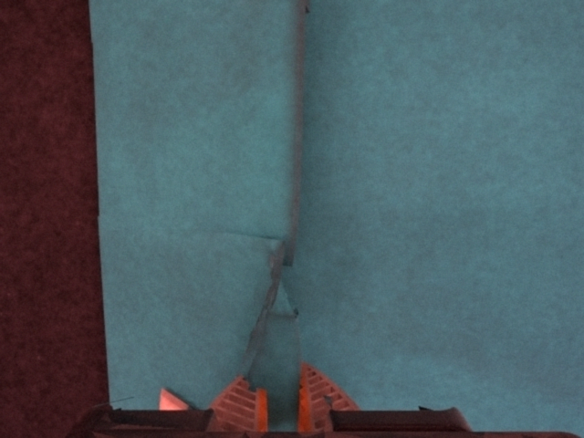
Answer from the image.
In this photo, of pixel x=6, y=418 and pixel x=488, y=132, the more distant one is pixel x=6, y=418.
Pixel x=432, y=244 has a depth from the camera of 18.0 centimeters.
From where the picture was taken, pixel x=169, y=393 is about 17.4 centimeters away.
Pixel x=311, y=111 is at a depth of 17.4 centimeters.
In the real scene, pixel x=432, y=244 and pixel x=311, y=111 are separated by 6.4 centimeters, point to point.
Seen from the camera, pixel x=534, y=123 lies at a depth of 17.3 centimeters.
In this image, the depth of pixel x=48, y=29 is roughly 17.6 centimeters.
